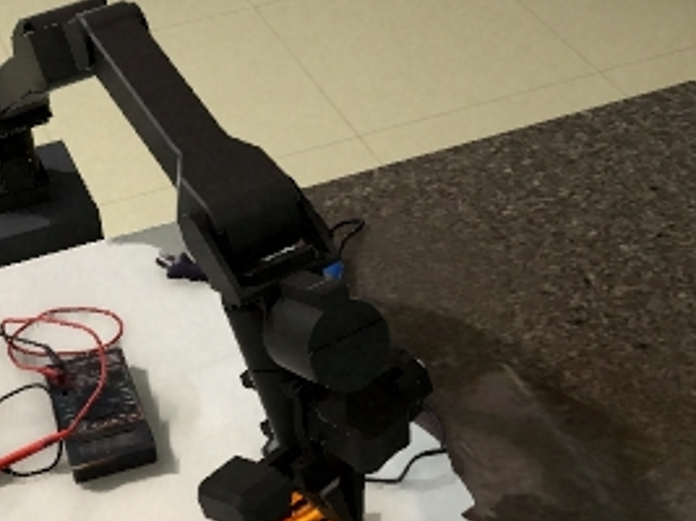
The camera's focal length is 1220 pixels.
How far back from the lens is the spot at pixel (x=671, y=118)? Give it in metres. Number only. 1.38
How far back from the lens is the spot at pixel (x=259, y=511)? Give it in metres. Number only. 0.78
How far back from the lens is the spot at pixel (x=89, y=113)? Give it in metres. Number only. 2.71
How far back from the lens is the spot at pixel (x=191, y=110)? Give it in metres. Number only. 0.82
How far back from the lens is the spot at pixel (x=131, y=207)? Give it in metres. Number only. 2.46
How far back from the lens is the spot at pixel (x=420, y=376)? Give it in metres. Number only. 0.87
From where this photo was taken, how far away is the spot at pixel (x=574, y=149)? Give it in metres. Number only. 1.33
